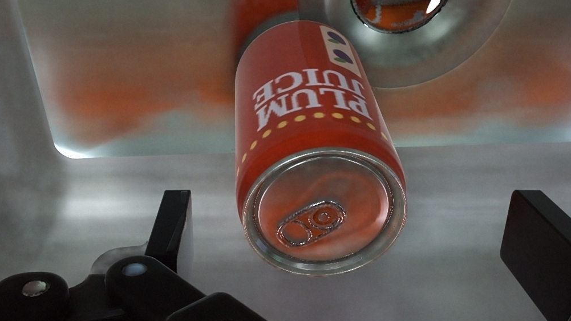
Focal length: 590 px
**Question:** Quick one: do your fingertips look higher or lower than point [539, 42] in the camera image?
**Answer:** Lower.

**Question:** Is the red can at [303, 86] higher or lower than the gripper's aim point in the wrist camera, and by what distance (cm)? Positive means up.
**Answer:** +2.2

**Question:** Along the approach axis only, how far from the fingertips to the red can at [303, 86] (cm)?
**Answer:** 4.3

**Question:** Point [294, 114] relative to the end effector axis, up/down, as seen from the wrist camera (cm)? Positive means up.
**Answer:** +1.8

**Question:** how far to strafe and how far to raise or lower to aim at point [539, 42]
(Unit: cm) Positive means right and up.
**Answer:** +10.4, +2.4

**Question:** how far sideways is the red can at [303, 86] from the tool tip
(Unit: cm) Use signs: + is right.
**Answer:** -0.8

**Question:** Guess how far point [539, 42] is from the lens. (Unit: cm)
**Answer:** 26.3

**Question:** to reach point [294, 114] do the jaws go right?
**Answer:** No.

